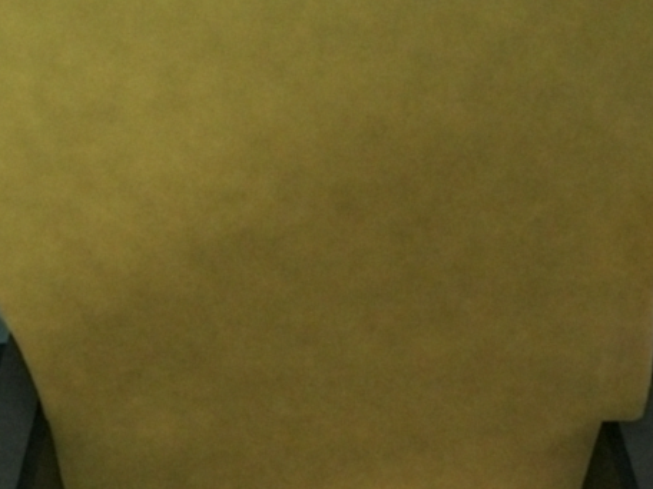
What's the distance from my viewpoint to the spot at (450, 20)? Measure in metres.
roughly 0.075 m

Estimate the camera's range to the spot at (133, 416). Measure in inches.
roughly 4.0 in

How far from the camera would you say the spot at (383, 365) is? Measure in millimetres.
roughly 97 mm

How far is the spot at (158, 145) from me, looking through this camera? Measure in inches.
roughly 3.2 in

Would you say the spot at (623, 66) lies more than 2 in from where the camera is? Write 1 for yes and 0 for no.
1

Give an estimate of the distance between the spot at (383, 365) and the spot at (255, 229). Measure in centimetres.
roughly 2.0 cm

